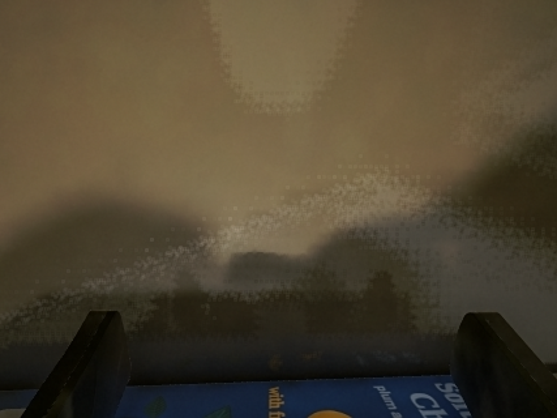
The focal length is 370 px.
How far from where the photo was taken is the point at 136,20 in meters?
0.136

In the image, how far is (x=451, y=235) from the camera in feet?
0.440

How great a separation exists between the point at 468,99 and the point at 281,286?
0.096 meters

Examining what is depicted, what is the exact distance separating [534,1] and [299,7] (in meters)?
0.087

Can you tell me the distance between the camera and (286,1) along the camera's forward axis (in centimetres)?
13.8

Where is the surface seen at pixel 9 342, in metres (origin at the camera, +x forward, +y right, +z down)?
(0.129, -0.096, 0.048)

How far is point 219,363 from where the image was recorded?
5.12 inches

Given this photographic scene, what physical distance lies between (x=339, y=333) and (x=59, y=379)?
0.089 meters

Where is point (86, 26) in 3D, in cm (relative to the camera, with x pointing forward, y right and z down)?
(13.6, -7.2, -6.8)

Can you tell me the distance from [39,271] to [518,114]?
182 mm

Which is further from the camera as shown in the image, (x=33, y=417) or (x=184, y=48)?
(x=184, y=48)

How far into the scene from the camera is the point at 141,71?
0.443 ft

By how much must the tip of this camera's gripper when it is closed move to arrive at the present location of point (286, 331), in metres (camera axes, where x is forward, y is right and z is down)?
(0.022, -0.001, 0.014)

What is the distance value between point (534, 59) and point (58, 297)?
7.60 inches

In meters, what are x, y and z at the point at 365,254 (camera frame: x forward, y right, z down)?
(0.133, 0.031, 0.016)

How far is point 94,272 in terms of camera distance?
131 millimetres

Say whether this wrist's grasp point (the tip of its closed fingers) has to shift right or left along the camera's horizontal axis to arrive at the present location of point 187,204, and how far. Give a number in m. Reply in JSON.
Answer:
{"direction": "left", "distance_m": 0.036}

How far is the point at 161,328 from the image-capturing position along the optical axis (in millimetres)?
130

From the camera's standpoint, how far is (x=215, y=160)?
13.4 cm

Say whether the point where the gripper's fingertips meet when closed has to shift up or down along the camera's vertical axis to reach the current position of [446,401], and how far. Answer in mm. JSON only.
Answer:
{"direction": "down", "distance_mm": 28}

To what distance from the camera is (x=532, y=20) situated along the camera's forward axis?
139mm

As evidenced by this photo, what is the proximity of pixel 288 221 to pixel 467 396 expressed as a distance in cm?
7.2

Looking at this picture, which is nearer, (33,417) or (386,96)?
(33,417)

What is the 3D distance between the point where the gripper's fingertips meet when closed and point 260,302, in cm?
2.5
